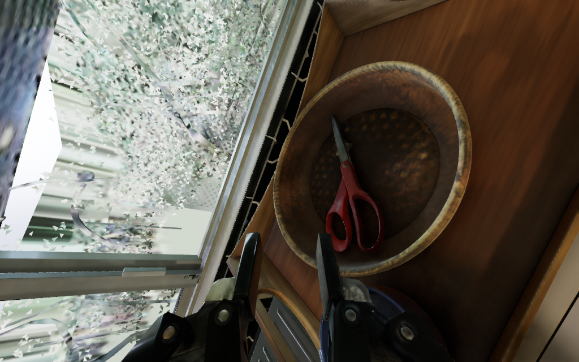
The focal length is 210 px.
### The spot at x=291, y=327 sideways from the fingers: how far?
0.004 m right

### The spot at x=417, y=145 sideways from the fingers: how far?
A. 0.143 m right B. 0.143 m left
A

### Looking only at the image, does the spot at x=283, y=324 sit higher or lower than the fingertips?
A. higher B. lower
B

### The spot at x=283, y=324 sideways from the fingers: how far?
0.011 m left

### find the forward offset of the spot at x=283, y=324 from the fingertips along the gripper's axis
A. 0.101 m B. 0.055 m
A

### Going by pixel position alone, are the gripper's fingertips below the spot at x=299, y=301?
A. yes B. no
B

